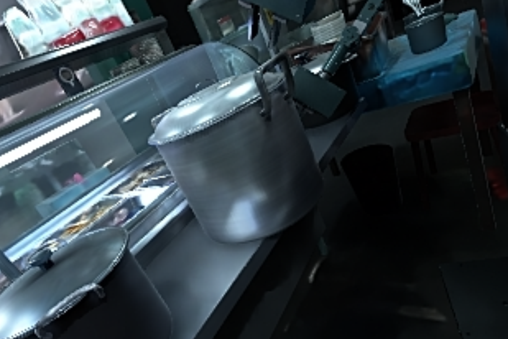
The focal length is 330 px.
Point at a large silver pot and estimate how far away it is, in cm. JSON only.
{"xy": [258, 163], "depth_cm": 69.2}
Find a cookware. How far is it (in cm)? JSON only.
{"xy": [87, 252], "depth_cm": 56.1}
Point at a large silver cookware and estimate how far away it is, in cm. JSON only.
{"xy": [221, 104], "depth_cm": 67.8}
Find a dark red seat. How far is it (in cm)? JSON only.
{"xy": [438, 122], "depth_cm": 158.0}
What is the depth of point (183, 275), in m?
0.779
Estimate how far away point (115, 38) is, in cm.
139.2
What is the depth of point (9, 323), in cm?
47.0
